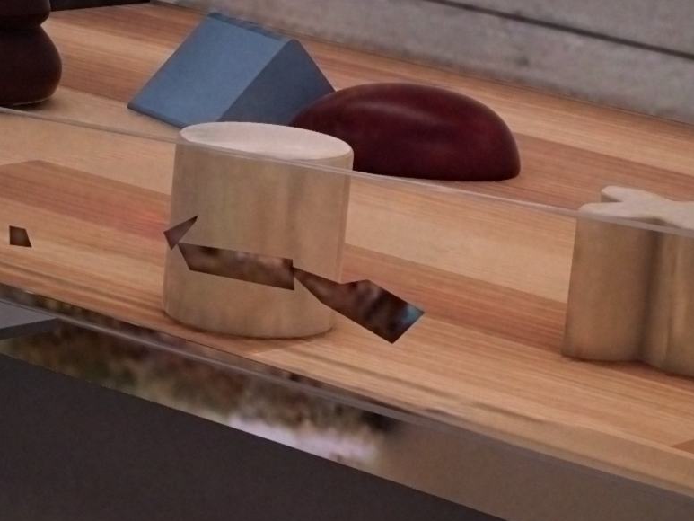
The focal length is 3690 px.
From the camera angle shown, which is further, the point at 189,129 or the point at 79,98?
the point at 79,98

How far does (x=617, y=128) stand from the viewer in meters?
0.803

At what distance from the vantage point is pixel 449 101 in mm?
735

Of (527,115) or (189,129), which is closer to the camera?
(189,129)

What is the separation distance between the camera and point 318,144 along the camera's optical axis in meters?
0.599

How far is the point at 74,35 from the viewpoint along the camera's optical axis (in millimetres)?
848

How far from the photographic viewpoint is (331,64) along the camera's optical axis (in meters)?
0.845

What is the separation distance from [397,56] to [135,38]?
0.062 m

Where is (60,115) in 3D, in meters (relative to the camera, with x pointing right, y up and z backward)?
(-0.059, 0.030, -0.755)

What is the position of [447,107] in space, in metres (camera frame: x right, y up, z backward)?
(0.020, 0.030, -0.733)

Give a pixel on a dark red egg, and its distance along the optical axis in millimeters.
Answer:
(424,141), 728 millimeters

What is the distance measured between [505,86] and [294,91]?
9.6cm

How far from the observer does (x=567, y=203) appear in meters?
0.720

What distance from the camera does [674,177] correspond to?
0.756m

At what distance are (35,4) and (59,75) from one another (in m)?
0.017

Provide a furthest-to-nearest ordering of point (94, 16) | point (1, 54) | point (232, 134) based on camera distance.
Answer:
point (94, 16) → point (1, 54) → point (232, 134)

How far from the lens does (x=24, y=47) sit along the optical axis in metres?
0.753

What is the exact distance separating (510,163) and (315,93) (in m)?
0.048
